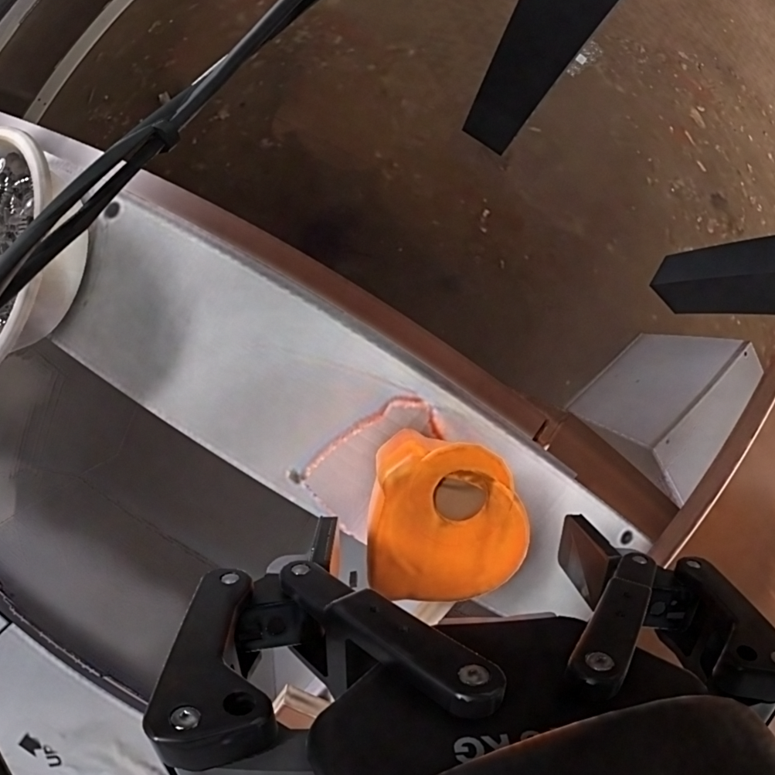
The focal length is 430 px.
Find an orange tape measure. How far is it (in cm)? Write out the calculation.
Location: (454, 503)
Endpoints: (368, 513), (527, 519)
Size in pixels = sqrt((527 - 368)^2 + (519 - 513)^2) = 159 px
Real size ≈ 6.0 cm
Distance = focal length * real size / size in pixels = 430 * 6.0 / 159 = 16.2 cm
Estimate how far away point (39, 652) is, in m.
0.195
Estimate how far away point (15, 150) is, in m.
0.106
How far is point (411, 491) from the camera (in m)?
0.149
